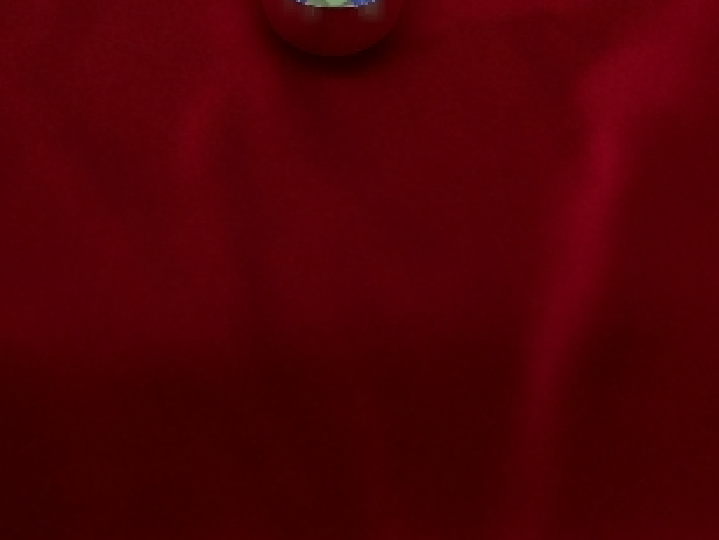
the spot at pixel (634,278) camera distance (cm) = 41.6
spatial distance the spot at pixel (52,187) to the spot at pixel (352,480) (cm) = 13.3
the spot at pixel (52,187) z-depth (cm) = 42.1
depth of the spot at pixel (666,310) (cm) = 41.1
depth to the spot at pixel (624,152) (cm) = 43.8
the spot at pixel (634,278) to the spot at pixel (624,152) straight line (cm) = 4.5
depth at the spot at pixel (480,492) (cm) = 38.1
